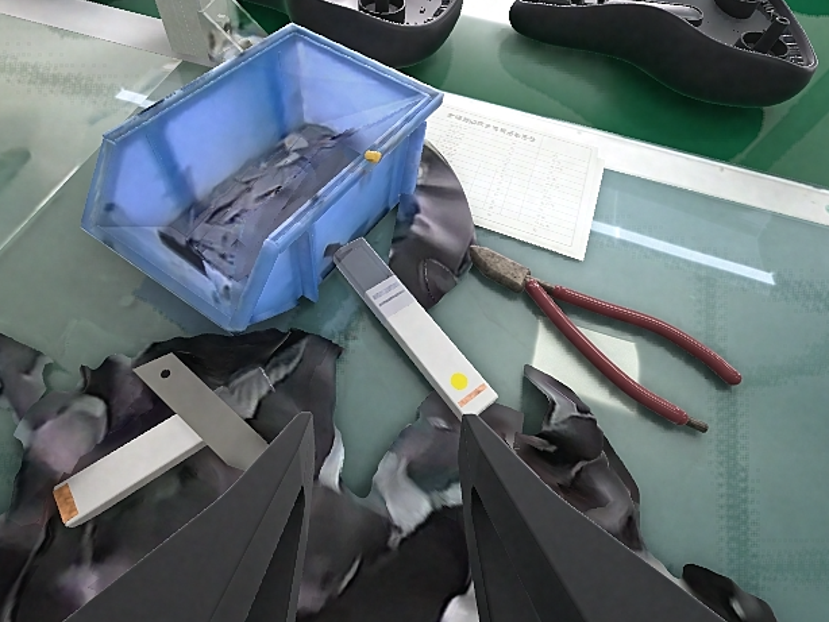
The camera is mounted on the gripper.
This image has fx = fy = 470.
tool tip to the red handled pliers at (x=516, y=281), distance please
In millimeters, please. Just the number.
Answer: 195
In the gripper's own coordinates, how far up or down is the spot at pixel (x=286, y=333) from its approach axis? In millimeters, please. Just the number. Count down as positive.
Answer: 46
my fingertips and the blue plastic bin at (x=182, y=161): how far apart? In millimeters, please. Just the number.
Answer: 230
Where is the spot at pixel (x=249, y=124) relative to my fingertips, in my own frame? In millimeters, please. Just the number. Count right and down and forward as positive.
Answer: [-87, -35, 236]
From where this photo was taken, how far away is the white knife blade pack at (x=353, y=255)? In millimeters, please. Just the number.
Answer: 281
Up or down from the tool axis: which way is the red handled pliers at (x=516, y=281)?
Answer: down
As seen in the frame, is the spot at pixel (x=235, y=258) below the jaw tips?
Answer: no
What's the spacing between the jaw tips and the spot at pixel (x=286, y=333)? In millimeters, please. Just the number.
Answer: 131
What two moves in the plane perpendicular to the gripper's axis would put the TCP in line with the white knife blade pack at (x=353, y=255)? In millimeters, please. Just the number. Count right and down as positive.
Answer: [-18, 33]
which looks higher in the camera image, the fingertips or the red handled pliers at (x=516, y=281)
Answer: the red handled pliers at (x=516, y=281)
